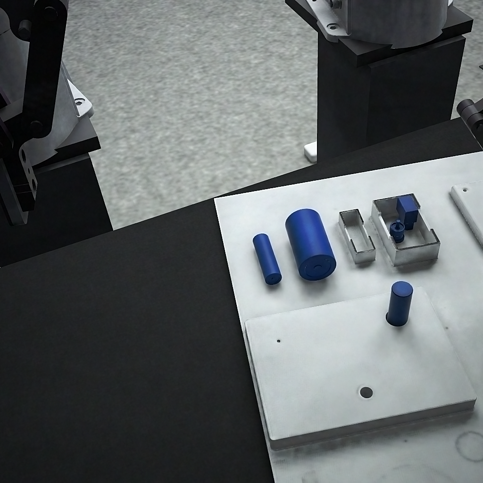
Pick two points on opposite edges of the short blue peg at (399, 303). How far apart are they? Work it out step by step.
Actual size ≈ 1.5 cm
Opposite edges: (389, 302), (410, 305)
Size in pixels = √((410 - 389)² + (305 - 302)²) = 21 px
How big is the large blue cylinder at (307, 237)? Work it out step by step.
Actual size ≈ 6.6 cm
Opposite edges: (298, 209), (321, 279)
Size in pixels = √((321 - 298)² + (279 - 209)²) = 74 px
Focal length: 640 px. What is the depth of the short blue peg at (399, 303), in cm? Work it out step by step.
Depth = focal length · actual size / size in pixels = 640 · 1.5 / 21 = 45.7 cm
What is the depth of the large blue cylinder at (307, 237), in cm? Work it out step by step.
Depth = focal length · actual size / size in pixels = 640 · 6.6 / 74 = 57.1 cm
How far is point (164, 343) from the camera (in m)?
0.54
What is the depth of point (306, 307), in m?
0.54
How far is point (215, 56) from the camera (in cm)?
231.9
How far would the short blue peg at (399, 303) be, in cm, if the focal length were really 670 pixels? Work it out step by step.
Depth = focal length · actual size / size in pixels = 670 · 1.5 / 21 = 47.9 cm
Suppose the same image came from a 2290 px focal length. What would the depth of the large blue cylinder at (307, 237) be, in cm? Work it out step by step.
Depth = focal length · actual size / size in pixels = 2290 · 6.6 / 74 = 204.2 cm
